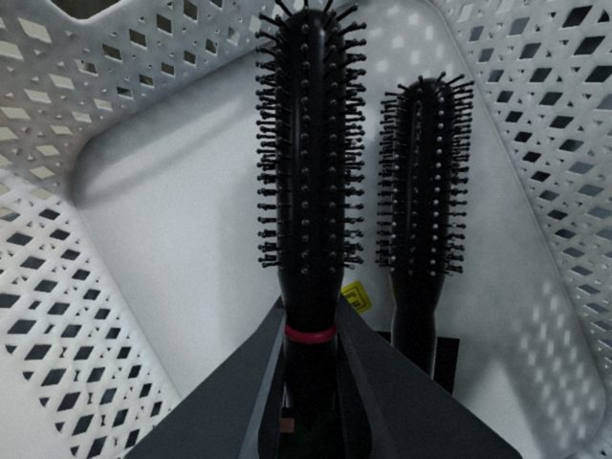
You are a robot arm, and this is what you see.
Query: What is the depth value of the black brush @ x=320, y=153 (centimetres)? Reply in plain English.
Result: Depth: 8.1 centimeters.
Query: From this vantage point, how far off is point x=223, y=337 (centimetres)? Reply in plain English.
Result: Around 14.6 centimeters.
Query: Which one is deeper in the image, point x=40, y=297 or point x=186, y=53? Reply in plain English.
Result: Point x=186, y=53 is farther.
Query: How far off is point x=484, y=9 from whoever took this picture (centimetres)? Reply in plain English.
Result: Its depth is about 11.6 centimeters.
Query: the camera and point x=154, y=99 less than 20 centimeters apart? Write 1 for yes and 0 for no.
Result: 1
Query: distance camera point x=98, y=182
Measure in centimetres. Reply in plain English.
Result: About 13.8 centimeters.
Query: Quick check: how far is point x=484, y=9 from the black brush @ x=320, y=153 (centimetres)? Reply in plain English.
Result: Looks like 12.0 centimeters.
